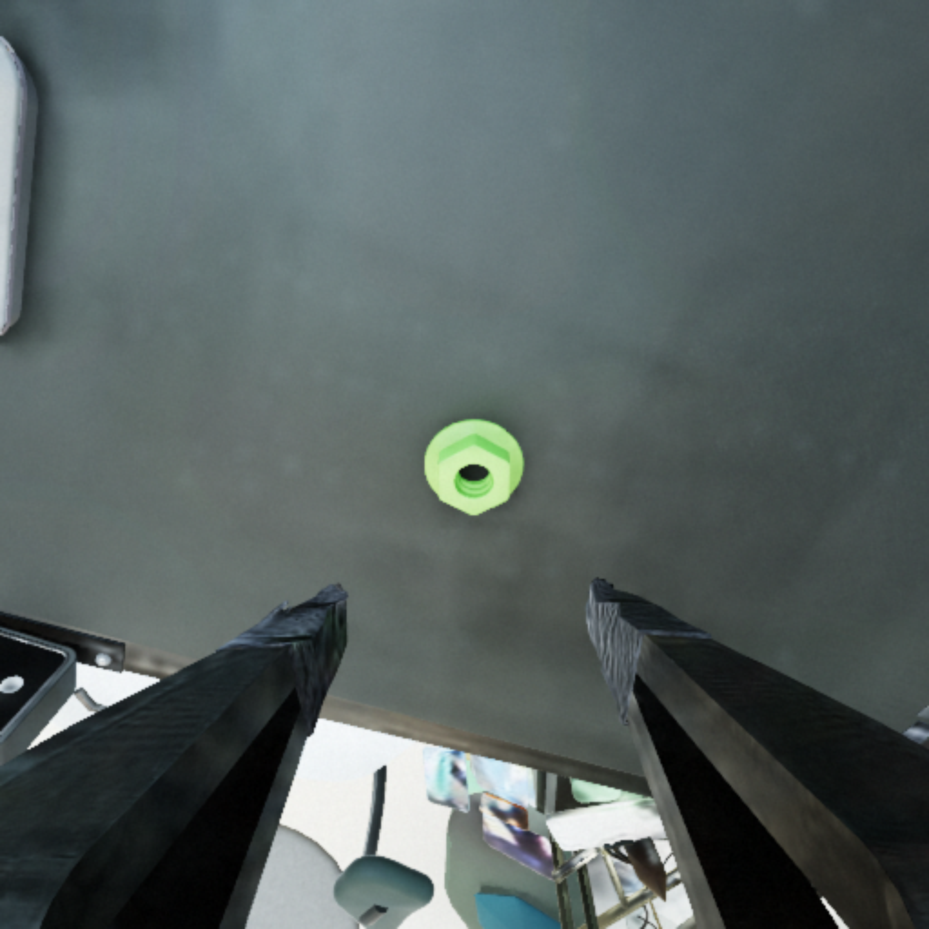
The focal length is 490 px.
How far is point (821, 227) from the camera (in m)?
0.140
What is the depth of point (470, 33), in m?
0.121
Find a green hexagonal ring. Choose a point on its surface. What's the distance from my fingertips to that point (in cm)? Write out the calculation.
Where the fingertips would meet: at (469, 594), depth ≈ 12.0 cm
Green hexagonal ring: at (472, 496), depth ≈ 16.8 cm
Forward = object depth − fingertip depth = 16.8 − 12.0 = 4.8 cm
Right of the fingertips ≈ 0.2 cm
Down from the fingertips ≈ -2.1 cm
Straight-line distance = √(forward² + right² + down²) = √(4.8² + 0.2² + (-2.1)²) = 5.2 cm
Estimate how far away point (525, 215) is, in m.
0.139
